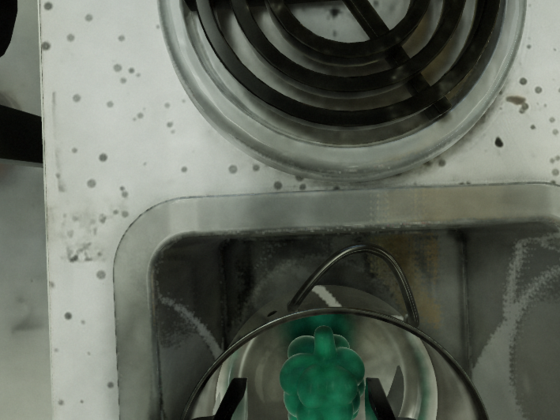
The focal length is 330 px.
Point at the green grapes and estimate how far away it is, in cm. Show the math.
Position in the image: (312, 385)
Edge pixels: (279, 372), (364, 372)
Size in the image = 364 - 279 = 85 px
Actual size ≈ 4.1 cm
Distance = focal length * actual size / size in the image = 330 * 4.1 / 85 = 15.9 cm
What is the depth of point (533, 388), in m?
0.149
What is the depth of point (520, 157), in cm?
13.0
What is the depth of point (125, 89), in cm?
12.5
